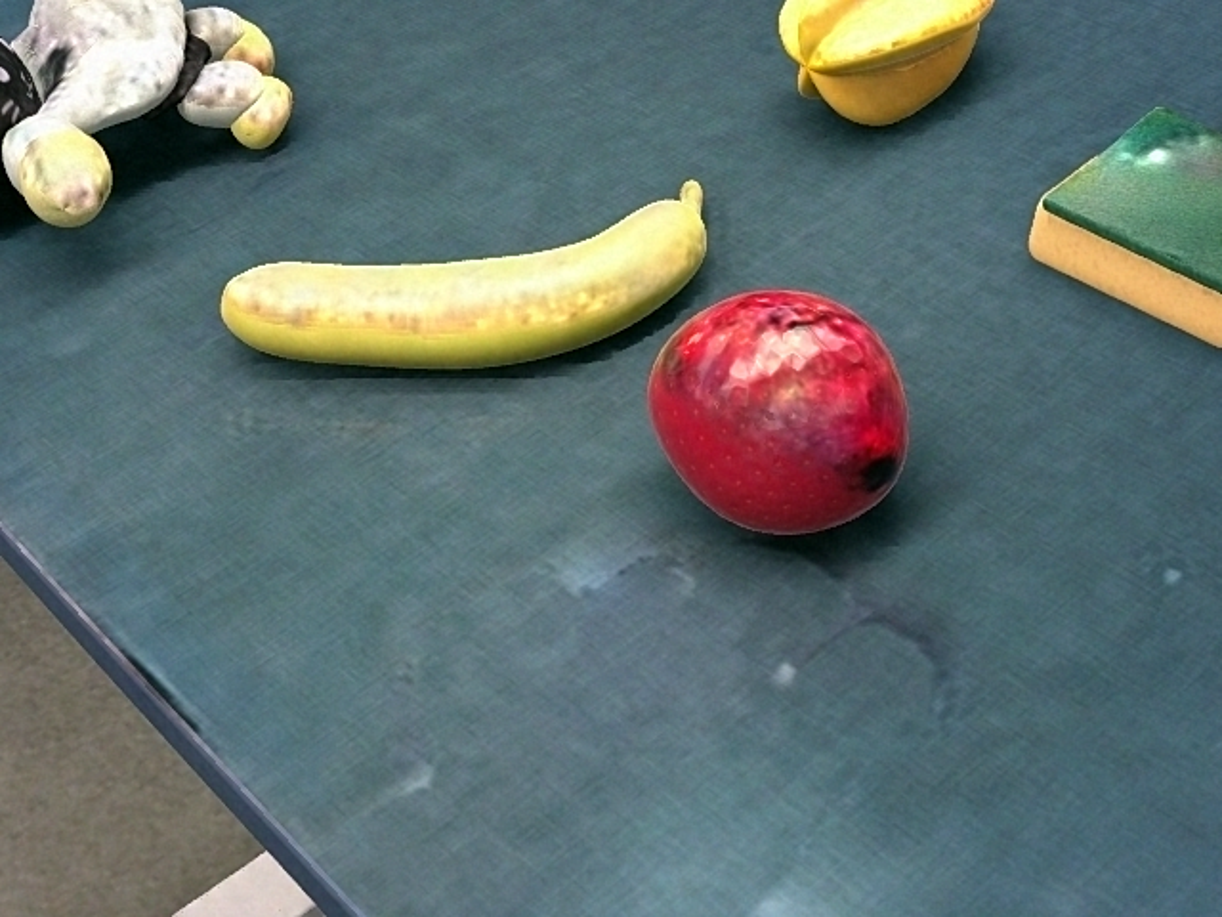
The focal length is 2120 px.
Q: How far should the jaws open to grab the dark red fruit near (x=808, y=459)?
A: 3.0 in
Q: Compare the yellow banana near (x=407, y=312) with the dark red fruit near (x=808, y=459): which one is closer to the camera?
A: The dark red fruit
